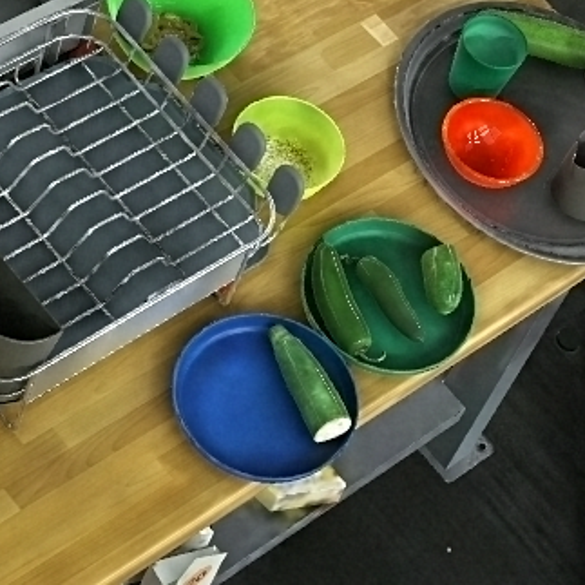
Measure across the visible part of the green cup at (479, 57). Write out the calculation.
Real size ≈ 7.0 cm
Opposite edges: (456, 51), (517, 68)
Size in pixels = √((517 − 456)² + (68 − 51)²) = 63 px
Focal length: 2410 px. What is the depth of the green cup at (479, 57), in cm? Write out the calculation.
Depth = focal length × real size ÷ size in pixels = 2410 × 7.0 ÷ 63 = 267.8 cm
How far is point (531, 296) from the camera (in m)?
2.559
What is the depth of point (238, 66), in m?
2.604
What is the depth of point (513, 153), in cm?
263.7
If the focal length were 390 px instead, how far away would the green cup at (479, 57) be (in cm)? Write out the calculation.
Depth = focal length × real size ÷ size in pixels = 390 × 7.0 ÷ 63 = 43.3 cm
